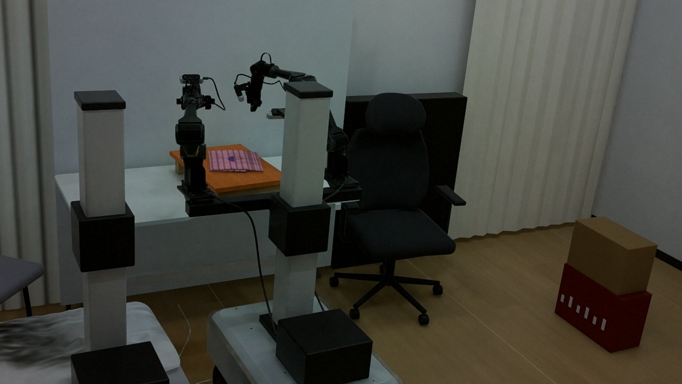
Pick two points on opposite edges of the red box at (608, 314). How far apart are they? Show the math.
Physical size: about 46.0 cm
Endpoints: (557, 297), (644, 327)
Size in the image = sqrt((644 - 557)^2 + (327 - 297)^2) = 92 px
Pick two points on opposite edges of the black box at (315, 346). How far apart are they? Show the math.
Physical size: about 35.8 cm
Endpoints: (275, 346), (372, 346)
Size in the image = 372 - 275 = 97 px
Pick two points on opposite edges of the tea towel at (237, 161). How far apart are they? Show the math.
Physical size: about 23.4 cm
Endpoints: (208, 161), (260, 161)
Size in the image = 260 - 208 = 52 px
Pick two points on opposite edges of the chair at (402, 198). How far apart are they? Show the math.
Physical size: about 98.9 cm
Endpoints: (391, 286), (415, 98)
Size in the image = sqrt((415 - 391)^2 + (286 - 98)^2) = 190 px
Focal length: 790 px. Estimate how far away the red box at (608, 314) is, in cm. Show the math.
Distance from the camera = focal length * physical size / size in the image = 790 * 46.0 / 92 = 395.0 cm
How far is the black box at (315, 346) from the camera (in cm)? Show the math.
Distance from the camera = focal length * physical size / size in the image = 790 * 35.8 / 97 = 291.6 cm
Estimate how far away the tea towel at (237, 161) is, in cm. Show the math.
Distance from the camera = focal length * physical size / size in the image = 790 * 23.4 / 52 = 355.5 cm
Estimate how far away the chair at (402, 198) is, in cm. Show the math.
Distance from the camera = focal length * physical size / size in the image = 790 * 98.9 / 190 = 411.2 cm
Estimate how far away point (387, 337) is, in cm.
388.6
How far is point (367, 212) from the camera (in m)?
4.21
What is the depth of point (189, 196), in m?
2.92
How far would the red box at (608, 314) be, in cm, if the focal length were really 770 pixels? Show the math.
Distance from the camera = focal length * physical size / size in the image = 770 * 46.0 / 92 = 385.0 cm
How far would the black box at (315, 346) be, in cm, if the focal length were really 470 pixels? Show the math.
Distance from the camera = focal length * physical size / size in the image = 470 * 35.8 / 97 = 173.5 cm
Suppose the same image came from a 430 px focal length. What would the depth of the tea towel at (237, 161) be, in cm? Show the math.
Distance from the camera = focal length * physical size / size in the image = 430 * 23.4 / 52 = 193.5 cm
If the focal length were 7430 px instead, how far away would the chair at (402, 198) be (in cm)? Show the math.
Distance from the camera = focal length * physical size / size in the image = 7430 * 98.9 / 190 = 3867.5 cm
